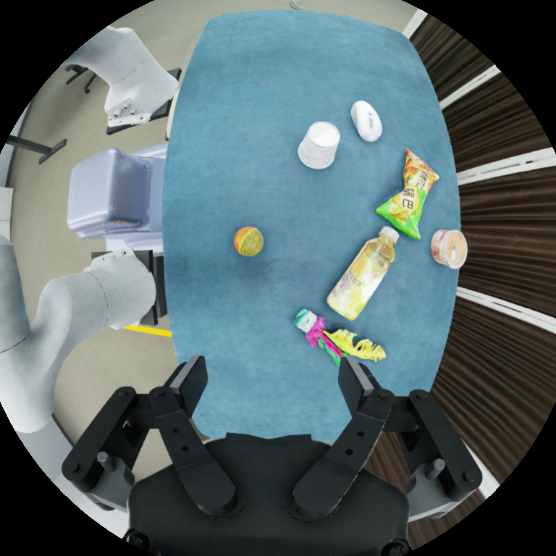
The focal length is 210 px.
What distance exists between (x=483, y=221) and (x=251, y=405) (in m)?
1.111

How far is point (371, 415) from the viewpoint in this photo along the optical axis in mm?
65

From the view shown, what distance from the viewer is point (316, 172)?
37.4cm

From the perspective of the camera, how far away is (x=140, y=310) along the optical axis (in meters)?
0.375

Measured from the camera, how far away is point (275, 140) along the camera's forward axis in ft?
1.189

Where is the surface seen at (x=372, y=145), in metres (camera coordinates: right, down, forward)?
(0.206, -0.289, 0.361)

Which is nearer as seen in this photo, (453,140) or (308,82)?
(308,82)

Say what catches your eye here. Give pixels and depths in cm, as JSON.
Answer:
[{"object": "yellow drink bottle", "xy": [358, 292], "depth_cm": 35.2}, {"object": "white cup", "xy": [316, 154], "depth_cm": 32.1}, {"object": "white computer mouse", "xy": [367, 121], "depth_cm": 32.2}, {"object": "small orange green ball", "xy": [253, 242], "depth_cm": 34.7}, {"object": "colourful feather shuttlecock", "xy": [308, 326], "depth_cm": 38.7}]

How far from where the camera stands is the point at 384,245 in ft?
1.123

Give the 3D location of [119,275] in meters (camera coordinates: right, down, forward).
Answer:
(-0.295, -0.005, 0.314)

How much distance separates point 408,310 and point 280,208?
0.365m

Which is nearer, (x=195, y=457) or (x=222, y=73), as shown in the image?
(x=195, y=457)

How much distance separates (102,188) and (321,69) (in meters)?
0.604

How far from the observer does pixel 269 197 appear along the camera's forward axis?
38.2 cm

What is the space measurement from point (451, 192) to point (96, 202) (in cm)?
87.8

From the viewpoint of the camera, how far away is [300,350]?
1.415 feet

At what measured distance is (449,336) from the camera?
737mm

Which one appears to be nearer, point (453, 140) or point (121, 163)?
point (121, 163)
